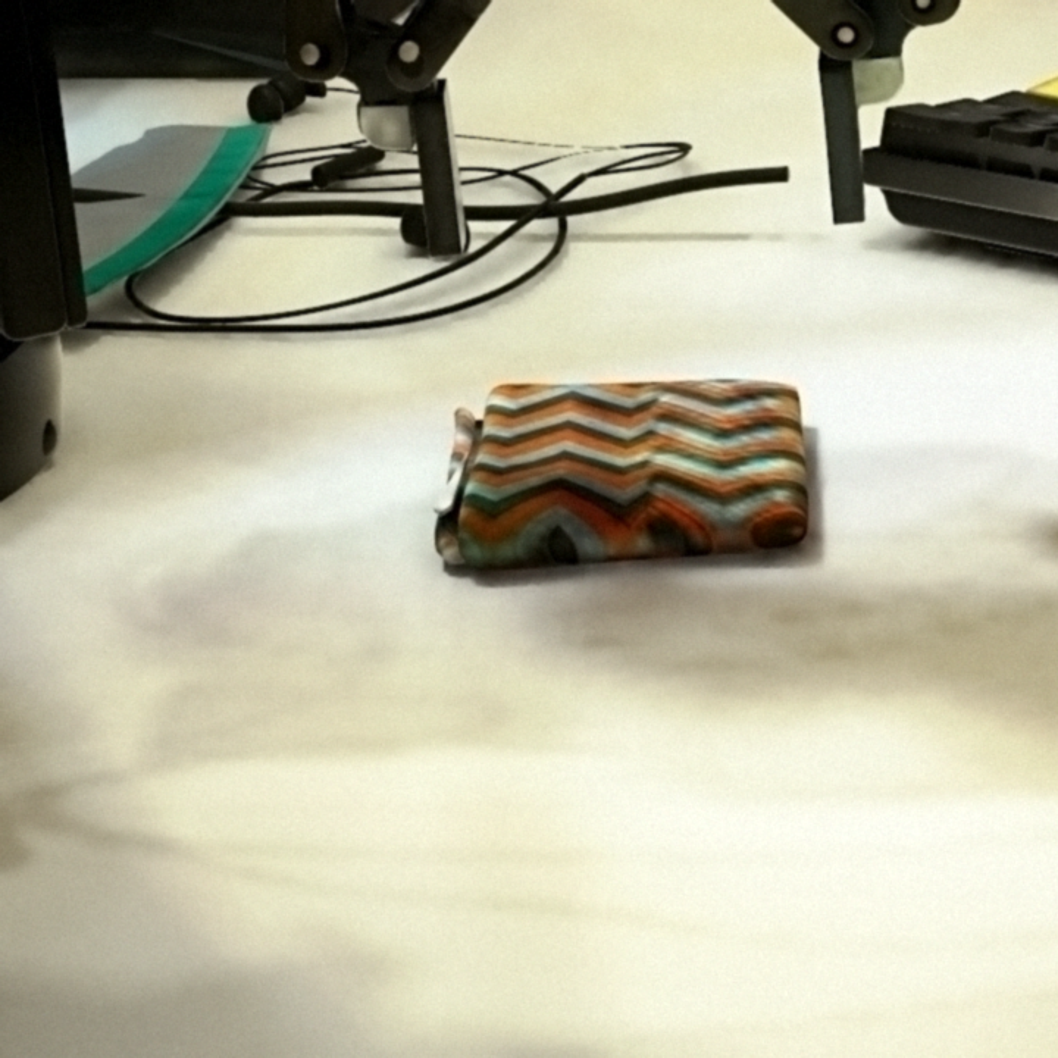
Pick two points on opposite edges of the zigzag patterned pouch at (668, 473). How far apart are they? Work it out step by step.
Physical size ≈ 8.3 cm
Endpoints: (448, 478), (806, 470)
Size in the image = √((806 − 448)² + (478 − 470)²) = 358 px
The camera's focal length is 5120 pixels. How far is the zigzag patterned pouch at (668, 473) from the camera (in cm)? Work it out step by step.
Distance = focal length × physical size ÷ size in the image = 5120 × 8.3 ÷ 358 = 118.7 cm
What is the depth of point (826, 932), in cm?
95.8
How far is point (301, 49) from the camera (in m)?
1.146
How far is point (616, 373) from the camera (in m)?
1.291
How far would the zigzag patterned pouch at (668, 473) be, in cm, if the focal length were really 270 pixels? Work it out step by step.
Distance = focal length × physical size ÷ size in the image = 270 × 8.3 ÷ 358 = 6.3 cm
